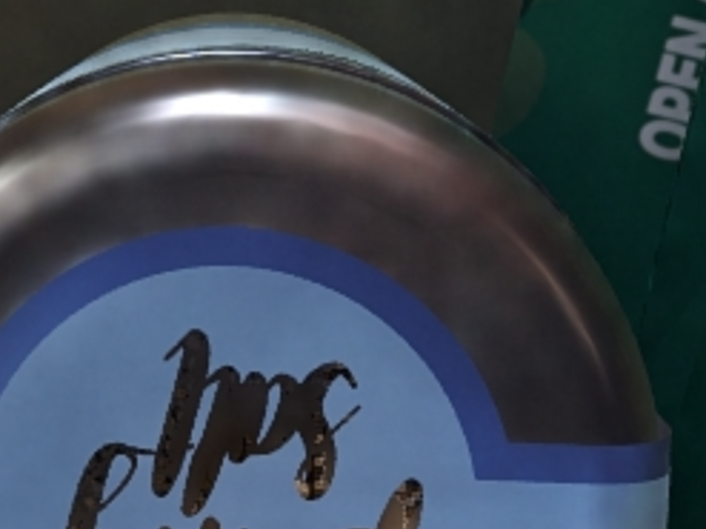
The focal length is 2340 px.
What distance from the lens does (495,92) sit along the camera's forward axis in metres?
0.31

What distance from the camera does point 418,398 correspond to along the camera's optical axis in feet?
0.55

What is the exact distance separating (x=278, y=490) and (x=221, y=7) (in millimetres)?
144

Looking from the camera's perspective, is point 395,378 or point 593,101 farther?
point 593,101

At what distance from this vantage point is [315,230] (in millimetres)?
167

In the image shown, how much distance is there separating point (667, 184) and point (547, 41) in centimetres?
1.7

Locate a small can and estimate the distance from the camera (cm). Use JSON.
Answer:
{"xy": [210, 410], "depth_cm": 16.8}

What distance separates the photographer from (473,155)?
0.17m

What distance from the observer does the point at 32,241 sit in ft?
0.55

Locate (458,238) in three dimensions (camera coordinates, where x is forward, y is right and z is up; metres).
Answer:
(0.168, 0.008, 0.002)

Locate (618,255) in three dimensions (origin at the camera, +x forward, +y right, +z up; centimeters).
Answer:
(22.2, 2.5, 0.1)

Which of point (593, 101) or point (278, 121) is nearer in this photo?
point (278, 121)

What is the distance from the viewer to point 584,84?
0.720ft

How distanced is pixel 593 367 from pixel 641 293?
0.05m

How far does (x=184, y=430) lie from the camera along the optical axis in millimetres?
168

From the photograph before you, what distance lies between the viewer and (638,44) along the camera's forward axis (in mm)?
219

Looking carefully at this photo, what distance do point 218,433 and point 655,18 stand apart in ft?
0.23
